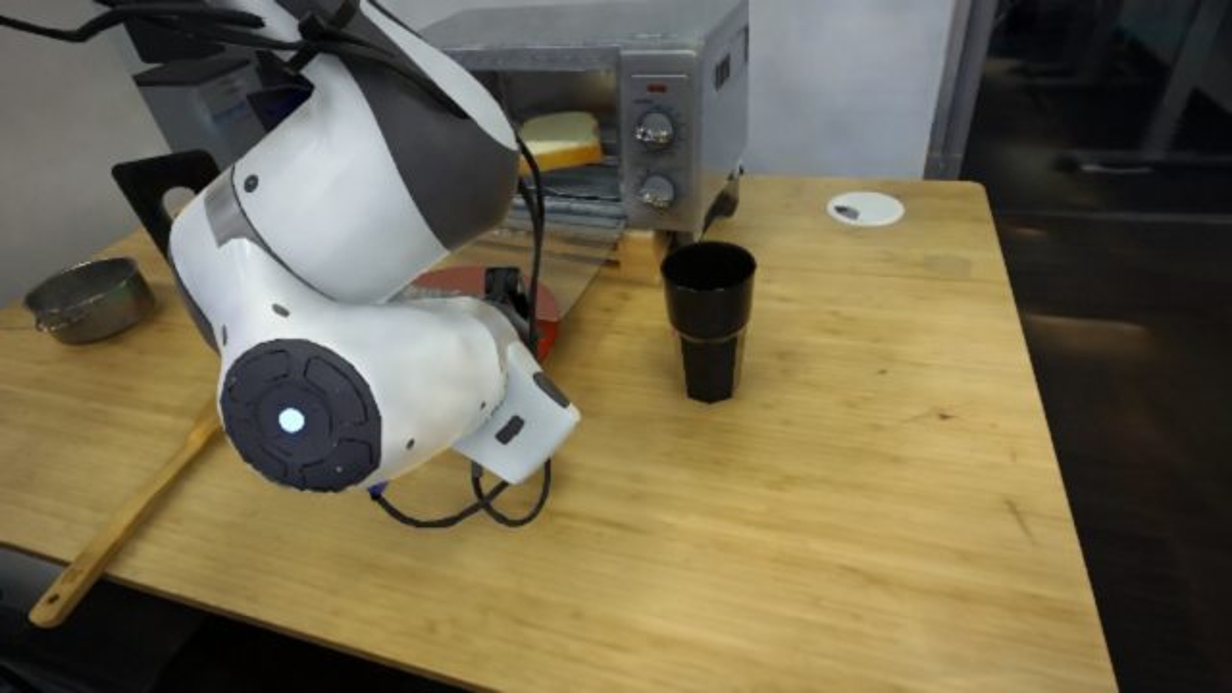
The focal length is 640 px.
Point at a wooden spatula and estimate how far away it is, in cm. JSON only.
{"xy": [72, 595], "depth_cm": 47.5}
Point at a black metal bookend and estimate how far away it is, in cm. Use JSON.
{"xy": [203, 170], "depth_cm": 81.5}
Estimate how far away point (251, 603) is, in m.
0.466
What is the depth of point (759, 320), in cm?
66.0
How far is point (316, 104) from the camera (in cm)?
28.2
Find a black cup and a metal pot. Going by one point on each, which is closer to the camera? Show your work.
Black cup: pixel (709, 376), depth ≈ 54.9 cm
Metal pot: pixel (102, 287), depth ≈ 82.8 cm
Compare the depths: 54.9 < 82.8
Closer: black cup
